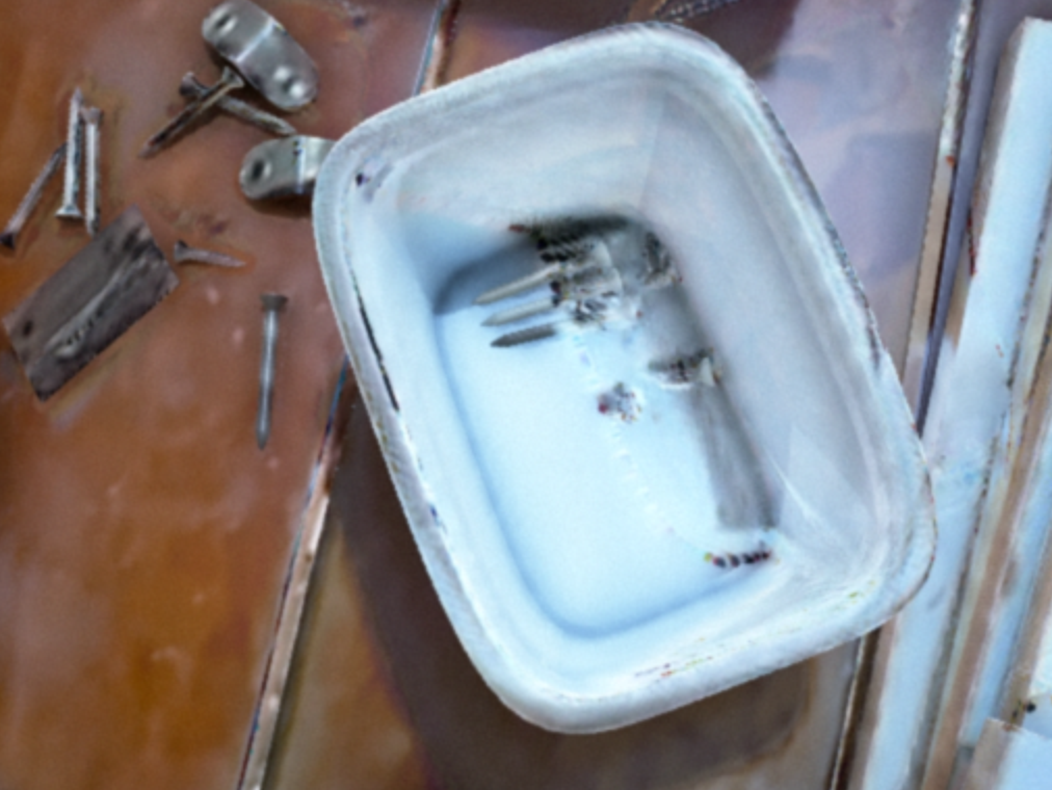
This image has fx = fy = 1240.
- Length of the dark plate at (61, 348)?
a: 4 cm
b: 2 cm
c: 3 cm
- a: 4 cm
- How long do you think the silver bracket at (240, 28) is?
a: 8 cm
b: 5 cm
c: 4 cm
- c: 4 cm
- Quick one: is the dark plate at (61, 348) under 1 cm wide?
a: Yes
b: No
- b: No
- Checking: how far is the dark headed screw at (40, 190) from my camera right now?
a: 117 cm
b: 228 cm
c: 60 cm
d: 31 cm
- d: 31 cm
